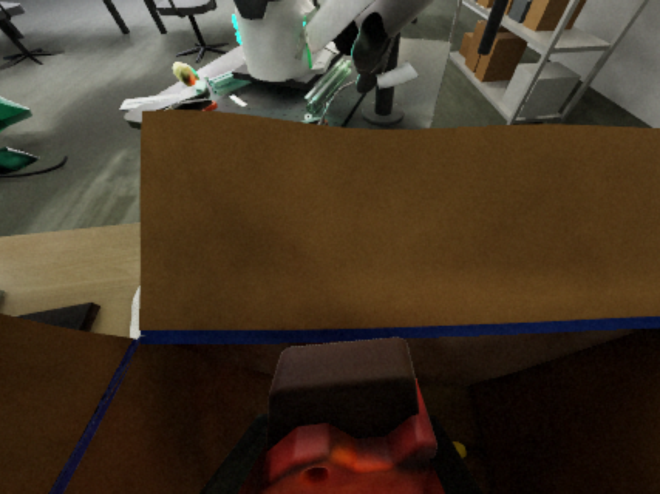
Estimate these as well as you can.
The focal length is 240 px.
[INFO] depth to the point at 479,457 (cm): 23.1
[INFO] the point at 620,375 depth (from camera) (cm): 11.2
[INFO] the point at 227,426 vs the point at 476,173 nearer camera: point at 476,173
